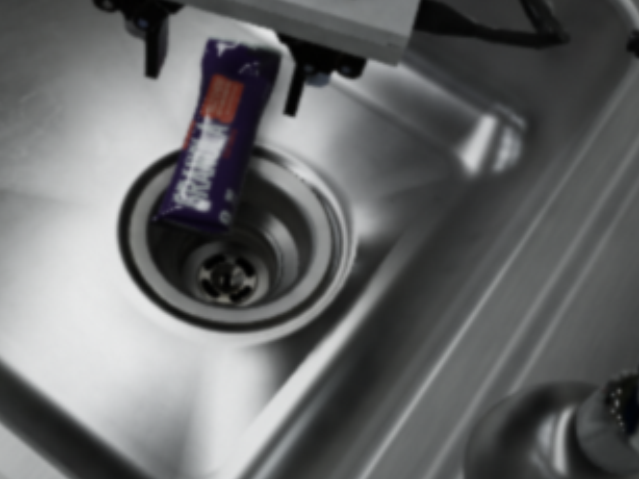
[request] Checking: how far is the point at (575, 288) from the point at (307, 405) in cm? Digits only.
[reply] 15.0
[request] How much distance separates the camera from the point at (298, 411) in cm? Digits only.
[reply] 41.8
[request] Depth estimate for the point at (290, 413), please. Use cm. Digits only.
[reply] 41.8
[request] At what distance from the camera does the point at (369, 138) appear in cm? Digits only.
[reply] 52.5
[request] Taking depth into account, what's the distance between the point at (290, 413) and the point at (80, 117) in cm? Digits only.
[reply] 21.4
